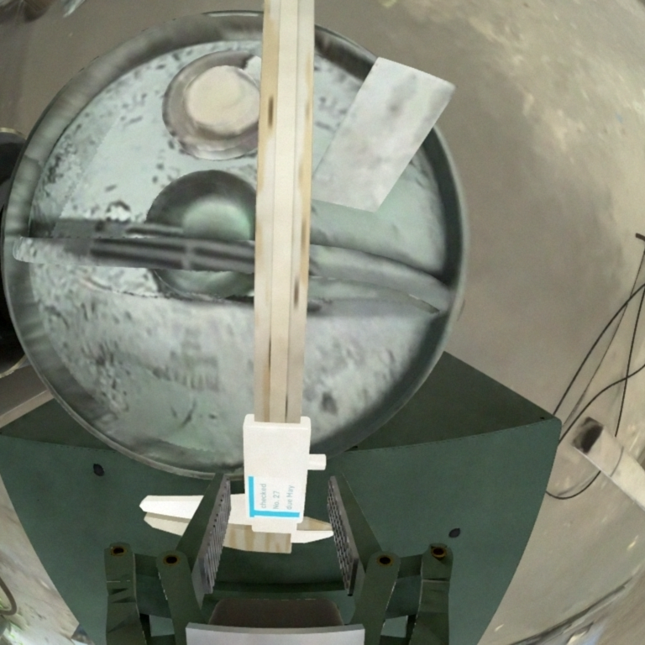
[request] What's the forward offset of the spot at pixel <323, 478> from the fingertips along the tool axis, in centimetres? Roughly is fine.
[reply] About 6 centimetres, forward only.
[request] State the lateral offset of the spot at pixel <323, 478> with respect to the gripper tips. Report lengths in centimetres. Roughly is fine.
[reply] Around 3 centimetres to the right.
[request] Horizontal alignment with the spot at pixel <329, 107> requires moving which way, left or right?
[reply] I'm going with right.
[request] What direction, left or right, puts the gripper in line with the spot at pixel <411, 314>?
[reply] Right, that's it.
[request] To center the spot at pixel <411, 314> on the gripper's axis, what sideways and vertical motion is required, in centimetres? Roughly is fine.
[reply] It's 7 centimetres to the right and 10 centimetres up in the gripper's frame.
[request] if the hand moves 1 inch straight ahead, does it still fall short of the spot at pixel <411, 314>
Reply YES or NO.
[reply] NO
